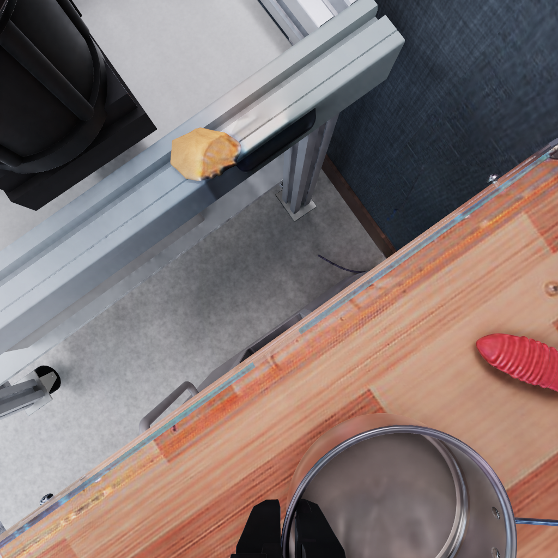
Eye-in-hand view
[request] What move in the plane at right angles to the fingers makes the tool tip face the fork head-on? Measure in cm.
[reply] Relative to where the gripper currently aims, the fork lies 12.6 cm right and 6.9 cm up.
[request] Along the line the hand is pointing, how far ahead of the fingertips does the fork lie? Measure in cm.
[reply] Along where the gripper points, the separation between its tips and the fork is 2.7 cm.
